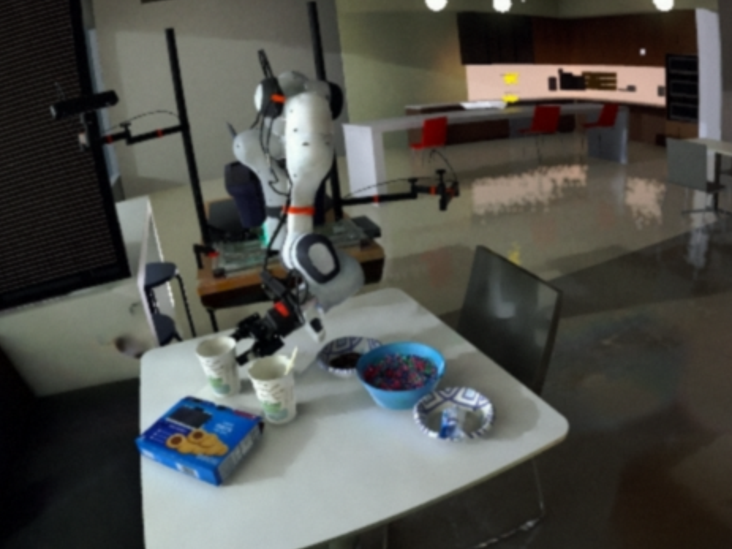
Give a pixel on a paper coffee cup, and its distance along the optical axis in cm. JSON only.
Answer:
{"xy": [225, 367], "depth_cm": 95.4}

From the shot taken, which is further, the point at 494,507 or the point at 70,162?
the point at 494,507

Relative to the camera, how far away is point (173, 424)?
2.777 feet

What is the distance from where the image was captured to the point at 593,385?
2.050 metres

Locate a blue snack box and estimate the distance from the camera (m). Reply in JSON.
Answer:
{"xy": [188, 431], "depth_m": 0.828}

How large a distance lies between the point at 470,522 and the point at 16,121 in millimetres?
1980

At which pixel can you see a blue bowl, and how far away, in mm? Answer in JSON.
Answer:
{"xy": [407, 397], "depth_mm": 877}

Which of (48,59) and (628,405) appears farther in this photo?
(628,405)

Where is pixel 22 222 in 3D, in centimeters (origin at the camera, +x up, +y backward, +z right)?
(17.3, -129.4, -111.8)

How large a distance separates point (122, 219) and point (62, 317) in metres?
1.122

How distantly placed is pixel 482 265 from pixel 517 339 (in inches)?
10.61

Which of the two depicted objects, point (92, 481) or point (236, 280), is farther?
point (236, 280)

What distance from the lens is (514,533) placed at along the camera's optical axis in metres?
1.378

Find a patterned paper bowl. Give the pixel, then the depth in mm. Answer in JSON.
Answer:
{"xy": [475, 415], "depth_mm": 872}

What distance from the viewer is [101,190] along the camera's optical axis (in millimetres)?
1366

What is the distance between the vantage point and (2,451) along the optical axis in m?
1.062

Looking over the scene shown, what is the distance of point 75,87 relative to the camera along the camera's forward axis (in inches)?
48.81

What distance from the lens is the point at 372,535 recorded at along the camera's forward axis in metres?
1.439

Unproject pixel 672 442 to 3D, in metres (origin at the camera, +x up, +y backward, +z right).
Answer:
(-0.673, -1.619, 1.261)

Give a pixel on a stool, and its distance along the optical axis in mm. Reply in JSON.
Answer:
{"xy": [162, 272], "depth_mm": 2574}

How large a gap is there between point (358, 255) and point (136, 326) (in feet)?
2.580

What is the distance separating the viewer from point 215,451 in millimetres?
776
